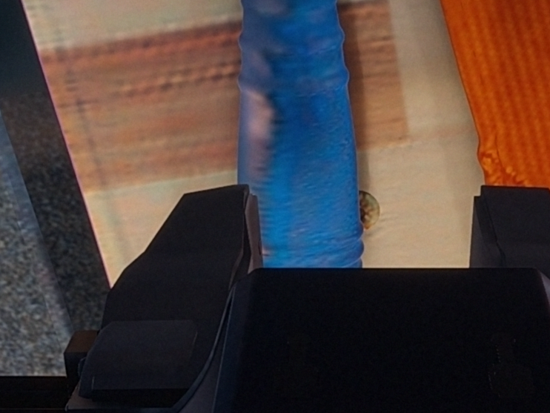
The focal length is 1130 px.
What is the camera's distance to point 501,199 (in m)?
0.160

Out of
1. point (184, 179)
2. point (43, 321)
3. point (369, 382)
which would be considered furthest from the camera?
point (43, 321)

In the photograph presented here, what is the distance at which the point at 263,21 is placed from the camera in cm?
19.0

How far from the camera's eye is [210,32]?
0.676 ft

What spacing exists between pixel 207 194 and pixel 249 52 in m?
0.039

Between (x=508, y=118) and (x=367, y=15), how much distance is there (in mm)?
32

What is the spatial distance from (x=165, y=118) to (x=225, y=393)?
0.135m

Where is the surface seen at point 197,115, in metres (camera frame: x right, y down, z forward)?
(-0.015, -0.017, 0.214)

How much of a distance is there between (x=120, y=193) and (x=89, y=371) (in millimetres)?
100

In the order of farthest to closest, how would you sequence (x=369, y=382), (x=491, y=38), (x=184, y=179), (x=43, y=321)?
(x=43, y=321) > (x=184, y=179) > (x=491, y=38) > (x=369, y=382)

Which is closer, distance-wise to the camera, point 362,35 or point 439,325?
point 439,325

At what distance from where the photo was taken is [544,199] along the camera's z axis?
0.522 feet

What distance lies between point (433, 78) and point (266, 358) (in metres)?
0.130

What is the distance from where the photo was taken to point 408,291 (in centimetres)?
9.4

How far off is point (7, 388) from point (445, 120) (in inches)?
4.17

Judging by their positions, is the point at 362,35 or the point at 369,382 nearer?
the point at 369,382

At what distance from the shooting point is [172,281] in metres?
0.140

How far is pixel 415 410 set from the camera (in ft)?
0.263

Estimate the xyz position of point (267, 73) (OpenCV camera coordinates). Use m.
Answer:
(-0.001, -0.023, 0.192)

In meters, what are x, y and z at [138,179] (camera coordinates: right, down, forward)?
(-0.026, -0.005, 0.221)

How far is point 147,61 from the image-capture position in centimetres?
20.9

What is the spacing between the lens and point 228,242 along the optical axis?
0.151 meters

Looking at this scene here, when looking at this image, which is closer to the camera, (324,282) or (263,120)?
(324,282)
